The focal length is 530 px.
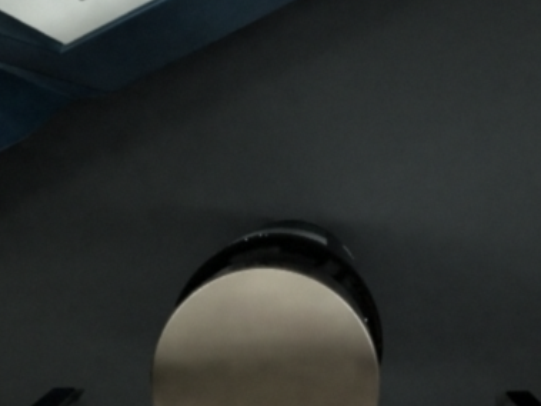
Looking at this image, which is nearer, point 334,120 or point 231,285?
point 231,285

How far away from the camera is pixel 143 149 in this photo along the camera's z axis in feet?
0.810

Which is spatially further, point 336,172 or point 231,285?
point 336,172

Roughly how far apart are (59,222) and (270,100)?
0.111 m

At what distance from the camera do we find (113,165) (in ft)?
0.815

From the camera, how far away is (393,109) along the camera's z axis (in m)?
0.236

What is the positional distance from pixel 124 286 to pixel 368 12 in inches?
6.56

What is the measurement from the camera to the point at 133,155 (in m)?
0.248

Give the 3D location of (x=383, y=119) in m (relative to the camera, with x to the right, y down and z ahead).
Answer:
(0.051, -0.038, 0.237)

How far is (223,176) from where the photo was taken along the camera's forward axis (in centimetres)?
24.4

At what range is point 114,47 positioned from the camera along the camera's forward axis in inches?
6.13

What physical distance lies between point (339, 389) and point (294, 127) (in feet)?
0.458

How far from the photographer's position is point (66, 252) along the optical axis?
0.251 metres

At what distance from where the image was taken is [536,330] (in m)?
0.233

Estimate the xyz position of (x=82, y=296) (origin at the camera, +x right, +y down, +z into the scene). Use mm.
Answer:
(-85, 42, 251)

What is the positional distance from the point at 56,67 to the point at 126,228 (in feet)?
0.355

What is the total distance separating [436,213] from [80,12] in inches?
6.53

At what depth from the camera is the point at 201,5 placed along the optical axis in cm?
15.4

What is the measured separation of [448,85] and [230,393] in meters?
0.170

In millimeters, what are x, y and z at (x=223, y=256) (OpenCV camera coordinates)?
(-13, 15, 153)
